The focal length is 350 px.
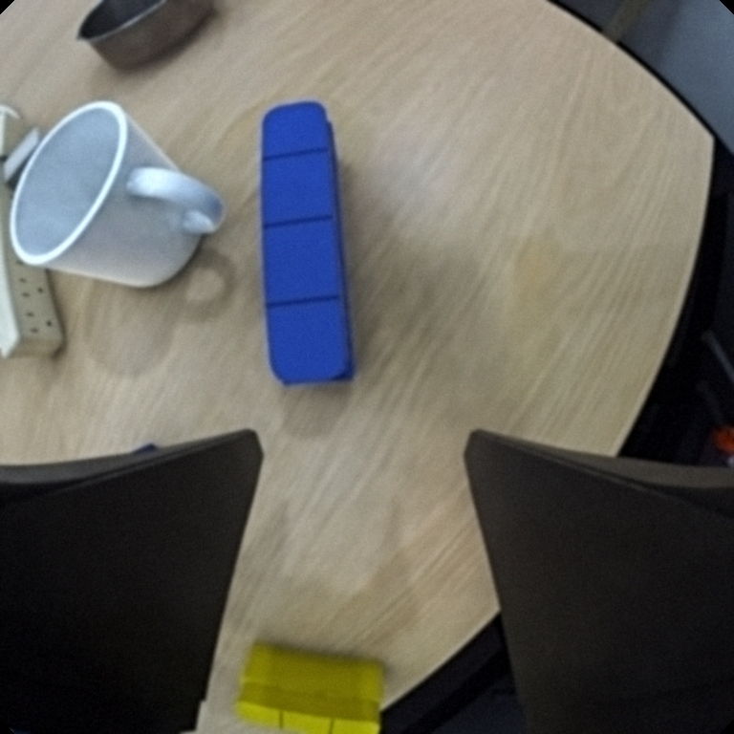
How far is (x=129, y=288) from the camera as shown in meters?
0.183

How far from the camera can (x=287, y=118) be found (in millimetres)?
123

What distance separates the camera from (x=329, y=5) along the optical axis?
17.4 cm

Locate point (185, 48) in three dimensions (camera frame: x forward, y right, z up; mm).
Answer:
(175, -149, 263)

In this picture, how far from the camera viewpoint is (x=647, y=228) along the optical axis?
18.0cm

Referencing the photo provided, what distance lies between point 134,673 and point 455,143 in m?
0.250

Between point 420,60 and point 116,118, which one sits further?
point 420,60

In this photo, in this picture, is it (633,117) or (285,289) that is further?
(633,117)

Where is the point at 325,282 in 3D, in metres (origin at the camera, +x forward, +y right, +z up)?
(0.126, -0.015, 0.031)

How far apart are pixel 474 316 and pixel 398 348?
1.79 inches

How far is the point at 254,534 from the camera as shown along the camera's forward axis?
0.619 feet

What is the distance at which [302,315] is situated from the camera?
4.97 inches

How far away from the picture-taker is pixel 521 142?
0.586 feet

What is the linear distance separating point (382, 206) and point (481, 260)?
6.2 cm

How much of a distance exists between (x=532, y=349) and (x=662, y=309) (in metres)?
0.117

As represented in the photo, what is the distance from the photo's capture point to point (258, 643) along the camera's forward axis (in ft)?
0.628

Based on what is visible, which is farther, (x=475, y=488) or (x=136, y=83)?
(x=136, y=83)
